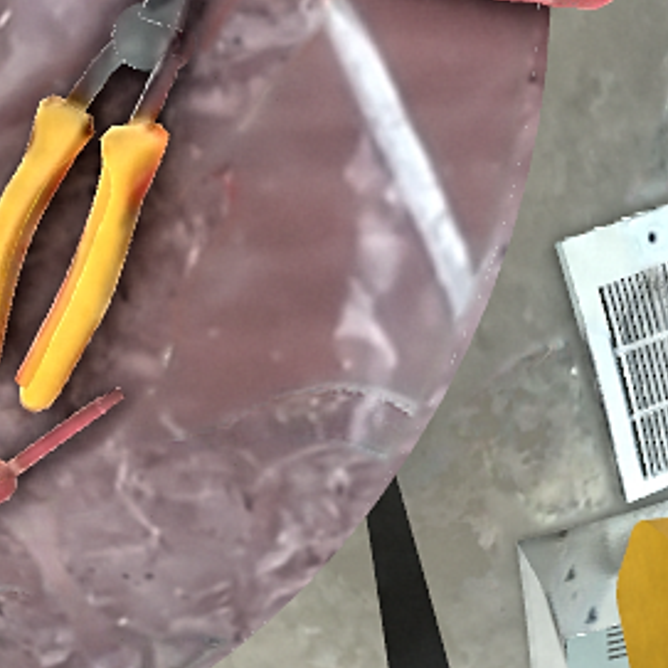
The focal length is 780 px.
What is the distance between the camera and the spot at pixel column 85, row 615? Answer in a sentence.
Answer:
Along the camera's viewing axis, the spot at pixel column 85, row 615 is 13.6 inches out.
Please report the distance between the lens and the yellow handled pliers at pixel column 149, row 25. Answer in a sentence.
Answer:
Seen from the camera, the yellow handled pliers at pixel column 149, row 25 lies at a depth of 11.3 inches.
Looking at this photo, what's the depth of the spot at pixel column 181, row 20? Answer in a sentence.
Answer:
The spot at pixel column 181, row 20 lies at roughly 11.4 inches from the camera.
